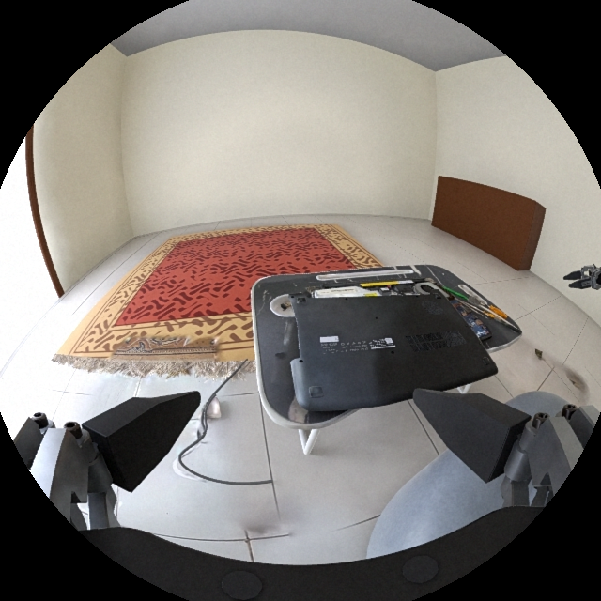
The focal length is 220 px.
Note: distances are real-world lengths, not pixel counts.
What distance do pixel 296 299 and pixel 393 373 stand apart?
8.66 inches

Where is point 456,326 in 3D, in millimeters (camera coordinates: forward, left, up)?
(346, -298, -49)

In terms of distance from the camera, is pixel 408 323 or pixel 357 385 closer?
pixel 357 385

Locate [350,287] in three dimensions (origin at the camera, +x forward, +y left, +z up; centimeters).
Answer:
(47.6, -11.0, 2.8)

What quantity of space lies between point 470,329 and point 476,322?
6.6 centimetres

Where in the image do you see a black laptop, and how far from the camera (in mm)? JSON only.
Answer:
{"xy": [377, 370], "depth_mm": 277}

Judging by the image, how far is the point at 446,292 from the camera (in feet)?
1.543

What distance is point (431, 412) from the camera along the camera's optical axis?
73mm

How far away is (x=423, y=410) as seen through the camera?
79 mm

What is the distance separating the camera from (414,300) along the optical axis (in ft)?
1.352

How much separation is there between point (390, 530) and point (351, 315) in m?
0.360

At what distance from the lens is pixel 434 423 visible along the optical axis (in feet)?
0.225

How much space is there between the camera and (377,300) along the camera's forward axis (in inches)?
16.26

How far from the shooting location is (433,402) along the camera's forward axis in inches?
2.86

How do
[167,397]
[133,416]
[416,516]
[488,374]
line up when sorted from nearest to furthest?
[133,416] → [167,397] → [416,516] → [488,374]

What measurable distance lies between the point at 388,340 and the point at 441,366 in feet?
0.317

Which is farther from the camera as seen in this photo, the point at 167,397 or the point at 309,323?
the point at 309,323

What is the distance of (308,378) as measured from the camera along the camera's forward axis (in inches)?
10.57
